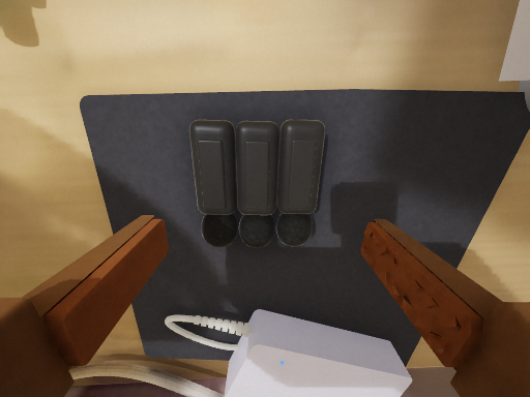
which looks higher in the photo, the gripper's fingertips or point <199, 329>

the gripper's fingertips

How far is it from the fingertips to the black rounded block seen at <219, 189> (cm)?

3.1 centimetres

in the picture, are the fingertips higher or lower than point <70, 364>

higher

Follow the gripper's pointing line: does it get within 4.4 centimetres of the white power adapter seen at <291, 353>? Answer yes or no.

no

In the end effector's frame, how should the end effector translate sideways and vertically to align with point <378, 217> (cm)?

6.0 centimetres to the right and 1.2 centimetres down

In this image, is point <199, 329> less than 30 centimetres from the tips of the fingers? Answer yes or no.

yes

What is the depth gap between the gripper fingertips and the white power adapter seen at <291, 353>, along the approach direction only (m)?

0.014 metres

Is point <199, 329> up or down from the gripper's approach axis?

down

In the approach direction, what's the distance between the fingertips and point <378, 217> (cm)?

3.7 centimetres

